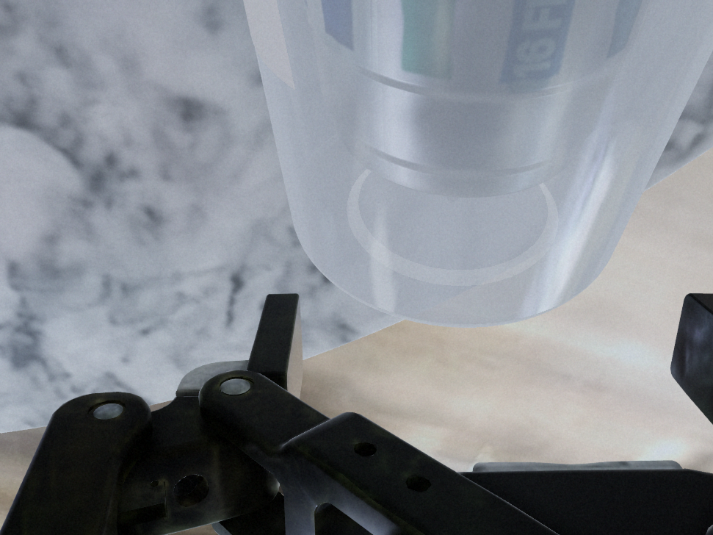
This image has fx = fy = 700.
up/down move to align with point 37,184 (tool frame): Up: 14 mm
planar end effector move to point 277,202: Left: 56 mm, then up: 6 mm
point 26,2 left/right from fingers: Left: 119 mm
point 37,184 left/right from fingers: Left: 134 mm
